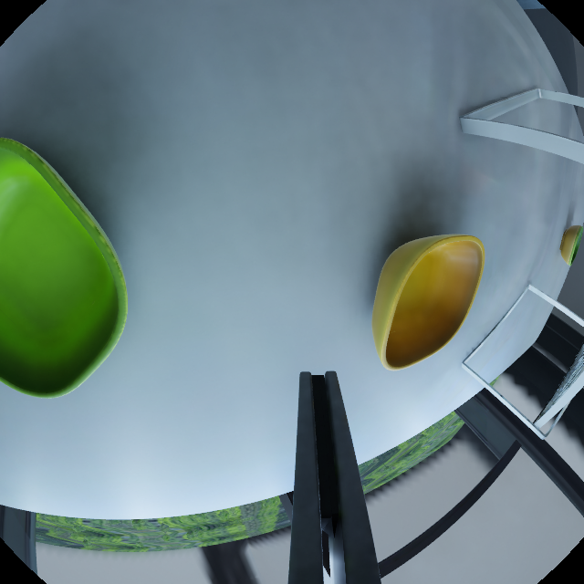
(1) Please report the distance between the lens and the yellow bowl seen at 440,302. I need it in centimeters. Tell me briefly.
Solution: In camera coordinates, the yellow bowl seen at 440,302 has a depth of 18.5 centimeters.
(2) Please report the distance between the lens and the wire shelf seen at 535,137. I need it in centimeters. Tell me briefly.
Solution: In camera coordinates, the wire shelf seen at 535,137 has a depth of 8.4 centimeters.
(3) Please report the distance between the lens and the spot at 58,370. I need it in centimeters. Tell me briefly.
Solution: In camera coordinates, the spot at 58,370 has a depth of 8.2 centimeters.
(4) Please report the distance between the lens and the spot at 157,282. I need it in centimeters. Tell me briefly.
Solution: In camera coordinates, the spot at 157,282 has a depth of 11.1 centimeters.
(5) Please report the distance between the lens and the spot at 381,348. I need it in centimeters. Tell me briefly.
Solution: In camera coordinates, the spot at 381,348 has a depth of 14.0 centimeters.
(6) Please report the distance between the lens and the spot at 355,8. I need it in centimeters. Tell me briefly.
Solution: In camera coordinates, the spot at 355,8 has a depth of 7.4 centimeters.
